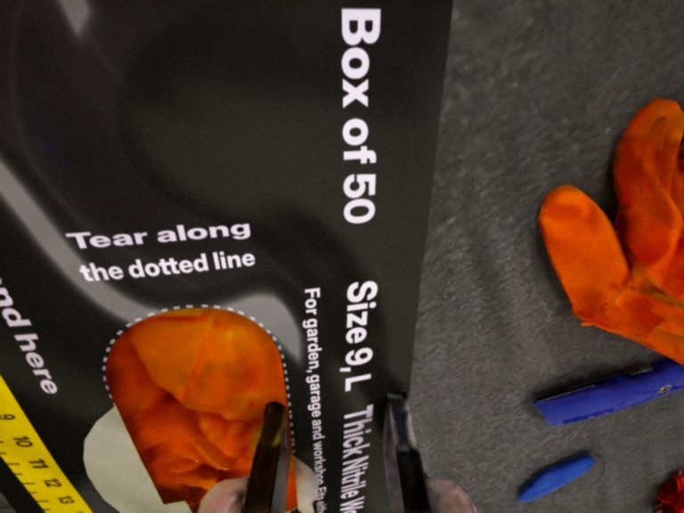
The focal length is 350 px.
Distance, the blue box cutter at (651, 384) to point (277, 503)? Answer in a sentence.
The blue box cutter at (651, 384) and point (277, 503) are 246 mm apart.

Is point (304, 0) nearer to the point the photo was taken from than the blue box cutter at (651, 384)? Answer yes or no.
yes

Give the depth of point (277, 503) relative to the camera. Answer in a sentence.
The distance between the lens and point (277, 503) is 91 mm.

